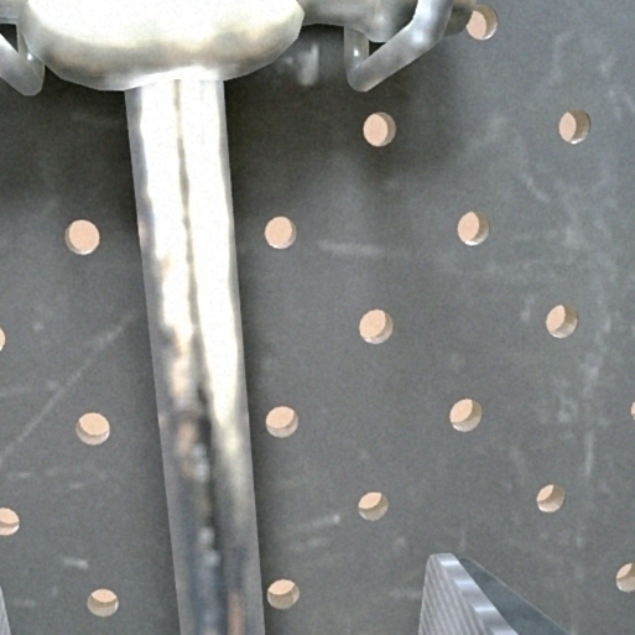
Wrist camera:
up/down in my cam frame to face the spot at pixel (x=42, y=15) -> up
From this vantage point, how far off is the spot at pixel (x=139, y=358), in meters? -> about 0.122 metres
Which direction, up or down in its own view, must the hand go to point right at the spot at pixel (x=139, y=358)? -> up
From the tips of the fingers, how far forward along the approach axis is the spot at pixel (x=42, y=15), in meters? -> about 0.026 metres
